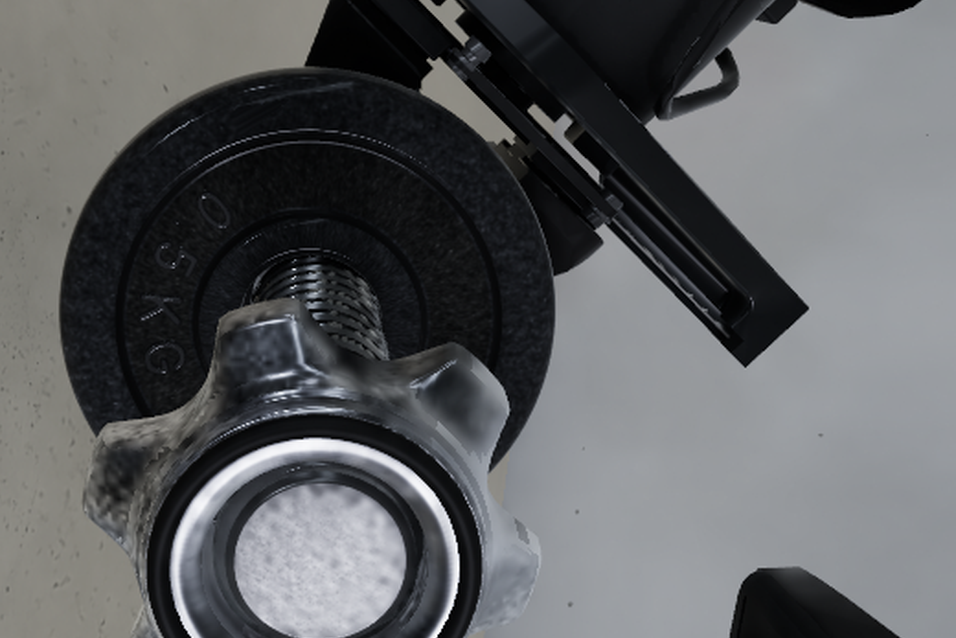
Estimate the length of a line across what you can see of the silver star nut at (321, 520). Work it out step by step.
Physical size ≈ 5.4 cm
Opposite edges: (90, 457), (536, 580)
Apparent size = sqrt((536 - 90)^2 + (580 - 457)^2) = 463 px
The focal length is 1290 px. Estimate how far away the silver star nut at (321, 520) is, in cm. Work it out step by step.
Distance = focal length * physical size / apparent size = 1290 * 5.4 / 463 = 15.0 cm
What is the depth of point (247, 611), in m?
0.15
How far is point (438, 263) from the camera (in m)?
0.24
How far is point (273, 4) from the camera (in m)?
0.58
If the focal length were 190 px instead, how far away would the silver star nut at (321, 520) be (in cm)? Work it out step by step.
Distance = focal length * physical size / apparent size = 190 * 5.4 / 463 = 2.2 cm
